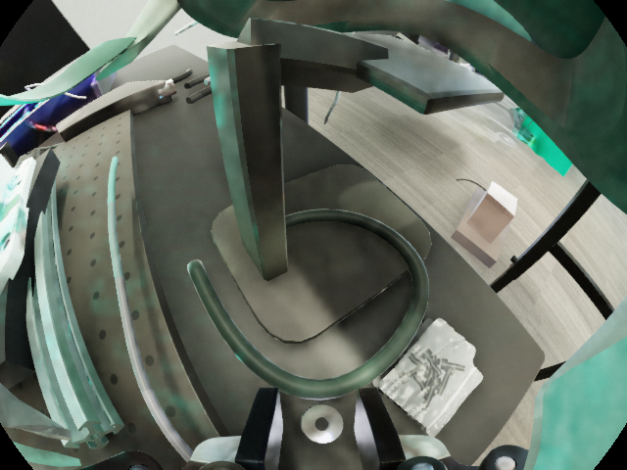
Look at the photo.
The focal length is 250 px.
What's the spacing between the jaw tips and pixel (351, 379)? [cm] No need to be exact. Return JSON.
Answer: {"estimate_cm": 2}
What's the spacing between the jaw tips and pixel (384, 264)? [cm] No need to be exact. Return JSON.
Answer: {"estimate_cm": 8}
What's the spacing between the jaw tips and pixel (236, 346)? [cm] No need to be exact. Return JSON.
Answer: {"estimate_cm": 5}
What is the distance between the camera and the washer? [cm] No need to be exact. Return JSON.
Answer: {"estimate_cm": 9}
